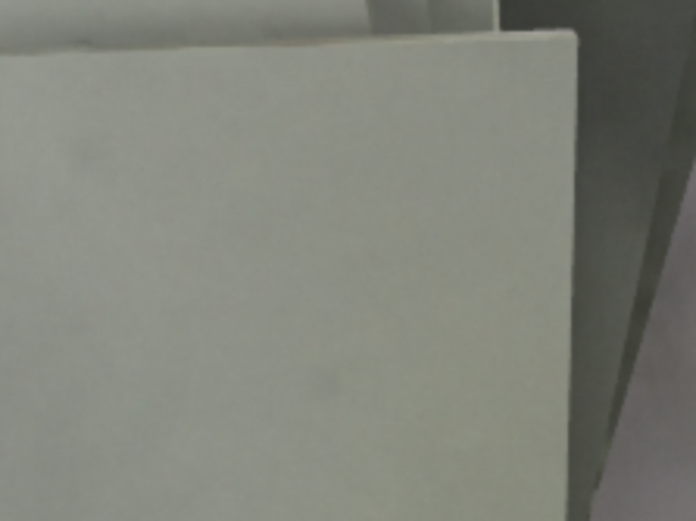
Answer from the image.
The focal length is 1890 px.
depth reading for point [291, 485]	118 millimeters
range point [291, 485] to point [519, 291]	19 millimeters
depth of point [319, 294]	114 millimeters
